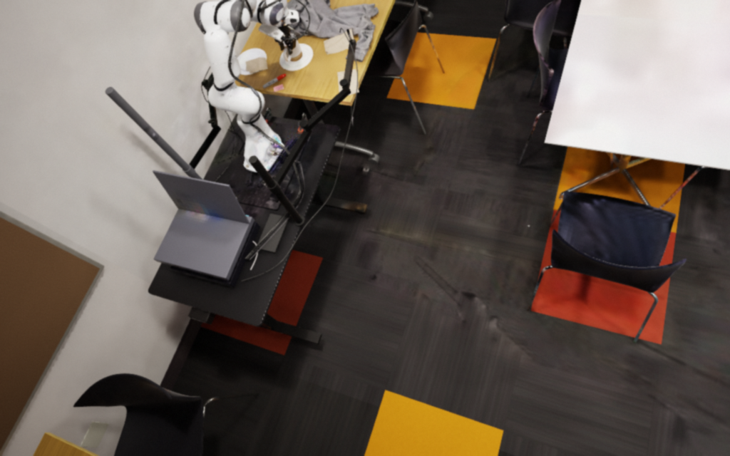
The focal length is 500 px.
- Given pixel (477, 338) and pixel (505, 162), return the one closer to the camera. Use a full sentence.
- In the comparison between pixel (477, 338) and pixel (505, 162), the closer to the camera is pixel (477, 338).
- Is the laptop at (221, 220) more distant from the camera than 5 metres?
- No.
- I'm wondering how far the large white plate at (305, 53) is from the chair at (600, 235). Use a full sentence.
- The vector from the chair at (600, 235) to the large white plate at (305, 53) has a length of 1.73 metres.
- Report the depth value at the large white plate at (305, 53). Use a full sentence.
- Along the camera's viewing axis, the large white plate at (305, 53) is 2.67 metres out.
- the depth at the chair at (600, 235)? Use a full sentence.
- Looking through the camera, the chair at (600, 235) is about 2.27 metres away.
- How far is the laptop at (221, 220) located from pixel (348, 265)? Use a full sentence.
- A straight line from the laptop at (221, 220) to pixel (348, 265) would be 0.96 metres long.
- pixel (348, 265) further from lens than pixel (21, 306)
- Yes.
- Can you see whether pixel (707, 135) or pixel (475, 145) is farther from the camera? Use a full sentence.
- Of pixel (707, 135) and pixel (475, 145), the one with the larger depth is pixel (475, 145).
